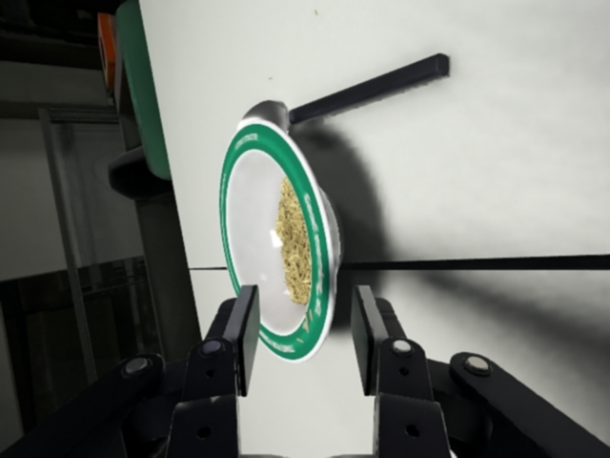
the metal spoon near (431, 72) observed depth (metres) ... 0.139
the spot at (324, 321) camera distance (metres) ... 0.168
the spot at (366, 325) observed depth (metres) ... 0.101
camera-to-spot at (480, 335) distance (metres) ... 0.147
